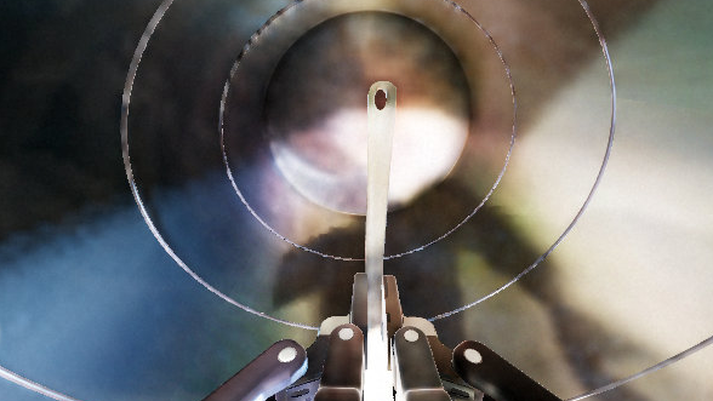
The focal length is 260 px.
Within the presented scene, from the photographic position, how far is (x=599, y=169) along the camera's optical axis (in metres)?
0.109

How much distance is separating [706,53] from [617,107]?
0.104 feet

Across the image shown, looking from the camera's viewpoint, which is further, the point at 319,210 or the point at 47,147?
the point at 319,210

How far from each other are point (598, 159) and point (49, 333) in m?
0.212

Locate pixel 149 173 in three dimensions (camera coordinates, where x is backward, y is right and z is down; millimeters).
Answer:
(-112, -85, -11)

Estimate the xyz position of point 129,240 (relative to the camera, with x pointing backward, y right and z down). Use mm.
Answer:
(-109, -91, 16)

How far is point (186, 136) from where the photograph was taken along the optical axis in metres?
0.125

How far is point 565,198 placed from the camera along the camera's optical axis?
12.8 centimetres

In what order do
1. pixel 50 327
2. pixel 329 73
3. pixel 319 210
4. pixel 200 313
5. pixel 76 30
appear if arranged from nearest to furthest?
pixel 76 30, pixel 50 327, pixel 200 313, pixel 329 73, pixel 319 210

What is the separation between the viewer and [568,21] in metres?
0.083

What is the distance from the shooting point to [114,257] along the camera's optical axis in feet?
0.343

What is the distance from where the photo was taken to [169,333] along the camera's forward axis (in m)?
0.123

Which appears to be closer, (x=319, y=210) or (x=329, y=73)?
(x=329, y=73)

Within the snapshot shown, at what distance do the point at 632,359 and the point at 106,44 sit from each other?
0.685ft

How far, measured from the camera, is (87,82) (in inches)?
2.89

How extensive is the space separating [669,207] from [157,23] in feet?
0.577

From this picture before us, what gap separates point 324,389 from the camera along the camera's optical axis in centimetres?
6.9

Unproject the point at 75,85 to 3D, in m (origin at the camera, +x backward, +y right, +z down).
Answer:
(-0.071, -0.073, -0.030)

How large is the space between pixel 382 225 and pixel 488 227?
0.084 metres

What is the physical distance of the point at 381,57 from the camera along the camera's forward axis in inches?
6.82

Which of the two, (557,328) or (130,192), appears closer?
(130,192)

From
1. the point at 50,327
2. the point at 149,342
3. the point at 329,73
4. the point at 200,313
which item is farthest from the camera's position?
the point at 329,73

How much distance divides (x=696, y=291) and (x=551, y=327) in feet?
0.193
